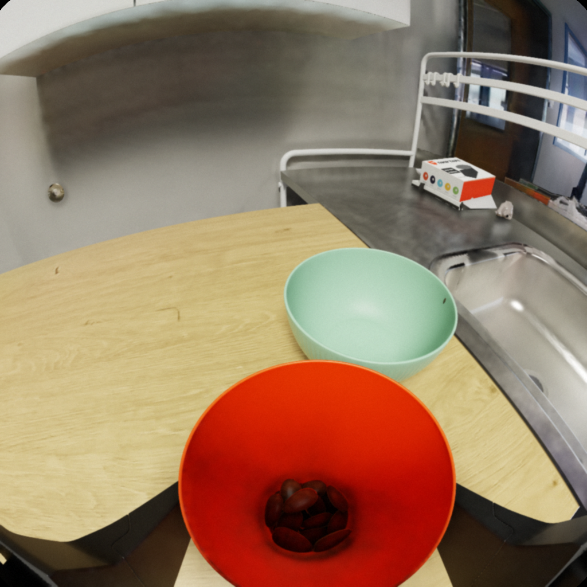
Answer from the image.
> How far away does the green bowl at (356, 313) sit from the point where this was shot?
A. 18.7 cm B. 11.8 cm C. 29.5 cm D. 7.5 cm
C. 29.5 cm
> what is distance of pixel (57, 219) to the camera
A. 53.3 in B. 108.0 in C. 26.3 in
C. 26.3 in
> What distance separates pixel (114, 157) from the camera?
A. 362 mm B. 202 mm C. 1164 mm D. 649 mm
D. 649 mm
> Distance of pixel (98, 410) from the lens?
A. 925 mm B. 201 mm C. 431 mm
B. 201 mm
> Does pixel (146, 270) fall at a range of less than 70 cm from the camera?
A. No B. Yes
B. Yes
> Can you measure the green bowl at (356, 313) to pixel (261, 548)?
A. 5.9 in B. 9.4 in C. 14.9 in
B. 9.4 in
